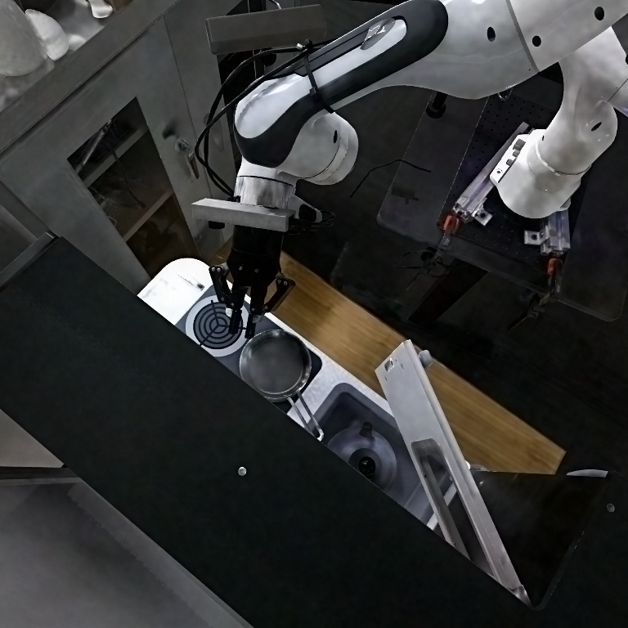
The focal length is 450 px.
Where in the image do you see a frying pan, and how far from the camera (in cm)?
(279,370), 80.9 cm

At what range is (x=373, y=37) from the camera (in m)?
0.446

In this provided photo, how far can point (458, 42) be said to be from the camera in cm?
43.0

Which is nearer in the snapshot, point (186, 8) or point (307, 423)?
point (307, 423)

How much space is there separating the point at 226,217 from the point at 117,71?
49.1 cm

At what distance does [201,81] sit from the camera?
1065 millimetres

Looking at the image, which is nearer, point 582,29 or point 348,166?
point 582,29

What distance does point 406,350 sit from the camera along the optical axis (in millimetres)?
469

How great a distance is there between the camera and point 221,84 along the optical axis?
1.136m

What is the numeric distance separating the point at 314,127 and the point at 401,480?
2.053ft

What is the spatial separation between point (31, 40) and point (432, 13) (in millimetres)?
634

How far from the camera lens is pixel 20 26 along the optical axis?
68.2 cm

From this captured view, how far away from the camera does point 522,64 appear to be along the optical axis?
43.9 centimetres

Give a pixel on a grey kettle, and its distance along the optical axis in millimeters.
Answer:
(352, 441), 774 millimeters

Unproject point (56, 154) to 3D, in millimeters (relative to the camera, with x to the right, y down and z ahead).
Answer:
(-474, -295, 837)

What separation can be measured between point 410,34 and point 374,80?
0.050 m

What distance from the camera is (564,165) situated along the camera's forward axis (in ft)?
2.860

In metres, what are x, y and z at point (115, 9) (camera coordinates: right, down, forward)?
(-0.338, -0.519, 0.774)

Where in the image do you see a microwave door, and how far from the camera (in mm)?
(411, 397), 501 mm
